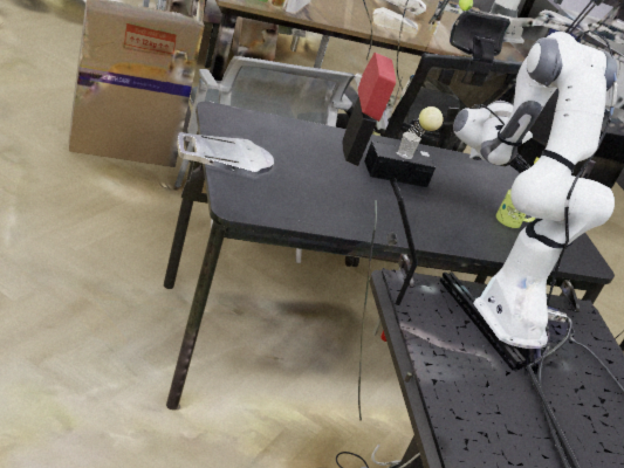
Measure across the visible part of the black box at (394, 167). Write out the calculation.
Actual span ≈ 21.9 cm
Opposite edges: (366, 156), (429, 182)
Span in pixels = √((429 − 366)² + (182 − 156)²) = 68 px
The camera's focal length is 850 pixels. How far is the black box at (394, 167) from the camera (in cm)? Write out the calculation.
Depth = focal length × actual span / span in pixels = 850 × 21.9 / 68 = 273.8 cm
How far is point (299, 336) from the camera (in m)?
3.16
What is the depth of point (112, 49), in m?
3.39
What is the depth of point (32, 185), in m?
3.37
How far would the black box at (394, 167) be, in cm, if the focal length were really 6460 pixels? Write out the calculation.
Depth = focal length × actual span / span in pixels = 6460 × 21.9 / 68 = 2080.5 cm
